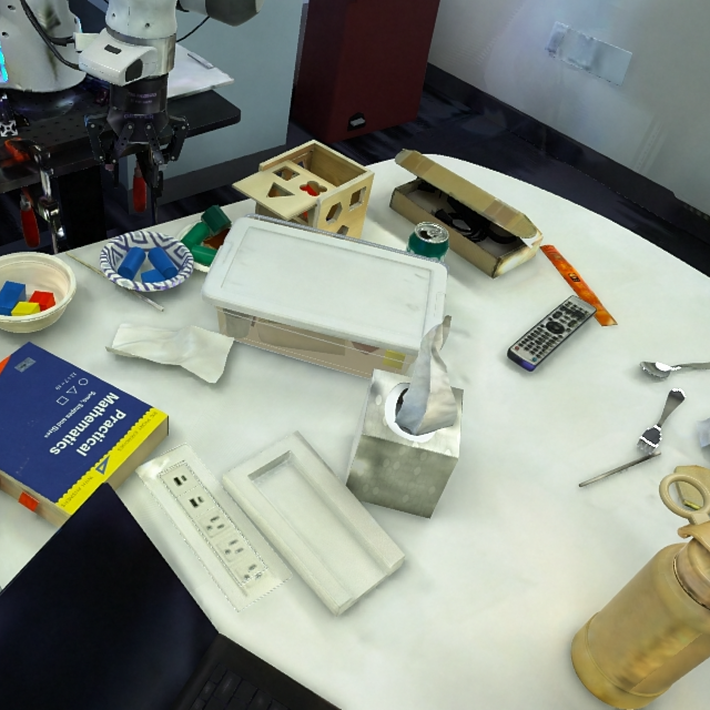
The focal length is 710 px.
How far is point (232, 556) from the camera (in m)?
0.829
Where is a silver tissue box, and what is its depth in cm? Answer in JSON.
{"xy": [382, 474], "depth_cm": 85.1}
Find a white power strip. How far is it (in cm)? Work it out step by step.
Pixel: (204, 501)
Edge pixels: (186, 542), (237, 505)
Size in pixels = √((237 - 186)² + (542 - 505)²) = 63 px
True size ≈ 7.9 cm
Distance from the camera = focal length × true size / size in pixels = 710 × 7.9 / 63 = 89.0 cm
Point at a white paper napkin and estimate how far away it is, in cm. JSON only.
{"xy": [208, 351], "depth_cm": 103.5}
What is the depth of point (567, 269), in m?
1.279
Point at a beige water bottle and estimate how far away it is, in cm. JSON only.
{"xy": [624, 665], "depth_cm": 69.8}
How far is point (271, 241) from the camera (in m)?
1.065
